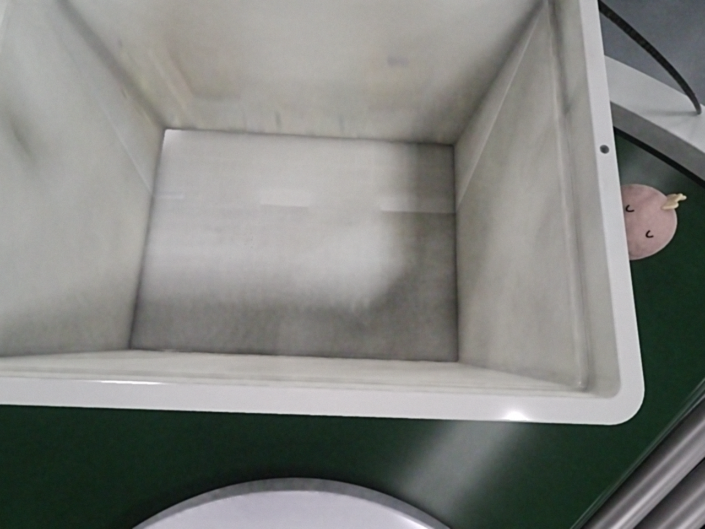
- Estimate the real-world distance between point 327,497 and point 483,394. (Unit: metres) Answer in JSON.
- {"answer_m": 0.241}
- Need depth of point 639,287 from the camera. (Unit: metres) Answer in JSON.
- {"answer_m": 0.432}
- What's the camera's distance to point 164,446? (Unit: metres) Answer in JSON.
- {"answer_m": 0.375}
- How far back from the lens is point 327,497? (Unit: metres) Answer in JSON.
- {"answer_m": 0.339}
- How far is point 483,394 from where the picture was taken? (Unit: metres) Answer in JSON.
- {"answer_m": 0.176}
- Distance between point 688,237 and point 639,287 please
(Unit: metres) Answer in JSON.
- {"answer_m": 0.098}
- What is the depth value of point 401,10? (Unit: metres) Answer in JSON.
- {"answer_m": 0.274}
